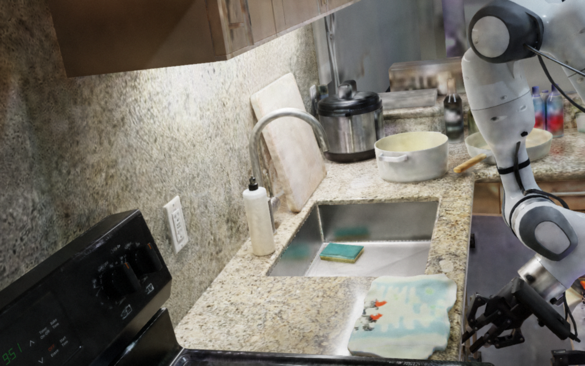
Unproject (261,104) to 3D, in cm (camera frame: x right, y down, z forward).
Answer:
(-9.2, -23.1, 189.1)

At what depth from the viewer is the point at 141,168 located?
1.302 metres

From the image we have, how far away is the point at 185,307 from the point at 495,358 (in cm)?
123.4

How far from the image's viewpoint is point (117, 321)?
39.42 inches

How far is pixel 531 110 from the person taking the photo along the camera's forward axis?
1.159 metres

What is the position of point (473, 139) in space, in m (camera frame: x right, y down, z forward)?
(0.655, -0.158, 2.320)

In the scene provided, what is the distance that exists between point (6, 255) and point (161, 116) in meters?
0.530

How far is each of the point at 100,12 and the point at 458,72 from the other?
1902 mm

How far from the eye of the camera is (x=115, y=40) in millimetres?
1041

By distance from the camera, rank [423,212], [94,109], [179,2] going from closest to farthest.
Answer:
[179,2] → [94,109] → [423,212]

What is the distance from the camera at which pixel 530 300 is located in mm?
1182

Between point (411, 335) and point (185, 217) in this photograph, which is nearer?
point (411, 335)

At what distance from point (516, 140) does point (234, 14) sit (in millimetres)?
568

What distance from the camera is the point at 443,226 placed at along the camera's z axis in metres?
1.720

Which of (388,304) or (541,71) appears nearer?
(388,304)

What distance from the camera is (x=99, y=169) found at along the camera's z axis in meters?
1.165

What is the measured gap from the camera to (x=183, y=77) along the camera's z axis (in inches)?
58.86
